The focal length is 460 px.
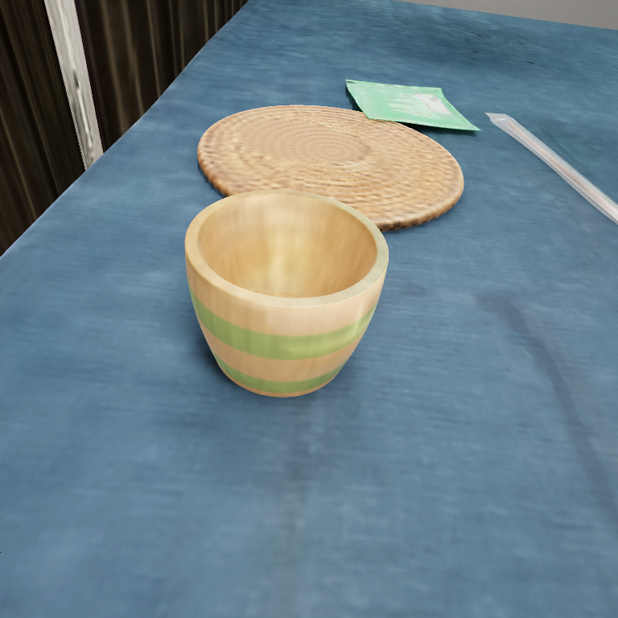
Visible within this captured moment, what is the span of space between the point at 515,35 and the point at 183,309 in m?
0.686

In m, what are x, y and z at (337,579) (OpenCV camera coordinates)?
(0.007, 0.065, 0.109)

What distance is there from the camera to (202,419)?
137 mm

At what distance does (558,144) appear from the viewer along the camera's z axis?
0.338 meters

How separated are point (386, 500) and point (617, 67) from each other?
649 millimetres

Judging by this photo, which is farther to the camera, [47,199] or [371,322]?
[47,199]

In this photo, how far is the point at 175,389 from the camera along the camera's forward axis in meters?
0.144

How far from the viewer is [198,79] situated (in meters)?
0.360

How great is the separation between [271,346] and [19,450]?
0.075m

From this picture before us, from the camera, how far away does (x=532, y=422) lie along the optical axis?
0.149 m

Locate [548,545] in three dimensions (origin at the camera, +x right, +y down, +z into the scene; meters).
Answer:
(0.063, 0.062, 0.120)

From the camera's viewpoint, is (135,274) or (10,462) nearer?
(10,462)

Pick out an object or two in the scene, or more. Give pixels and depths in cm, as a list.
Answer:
- small cup (253, 261): 15.9 cm
- plastic wrapped straw (503, 121): 35.1 cm
- green packet (398, 107): 33.9 cm

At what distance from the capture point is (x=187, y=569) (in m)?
0.107

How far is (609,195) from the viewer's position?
28.3cm

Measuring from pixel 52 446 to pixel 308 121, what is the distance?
250 mm

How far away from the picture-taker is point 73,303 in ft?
0.549

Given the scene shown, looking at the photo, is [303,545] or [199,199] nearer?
[303,545]
